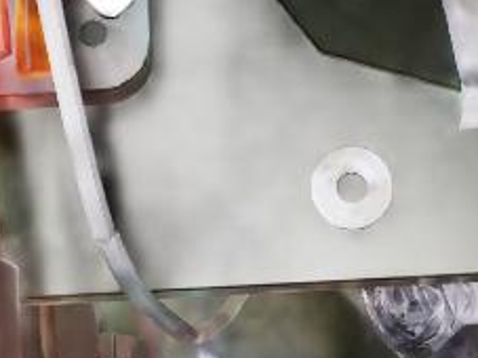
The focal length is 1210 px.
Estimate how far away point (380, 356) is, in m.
1.11
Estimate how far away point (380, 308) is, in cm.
106.8
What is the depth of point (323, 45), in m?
0.27
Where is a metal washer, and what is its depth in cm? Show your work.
Location: (367, 169)
Opposite edges: (322, 158), (380, 216)
Apparent span = sqrt((380 - 322)**2 + (216 - 158)**2) = 82 px
Real span ~ 1.9 cm
Distance from the camera = focal length * real span / apparent span = 1210 * 1.9 / 82 = 28.0 cm
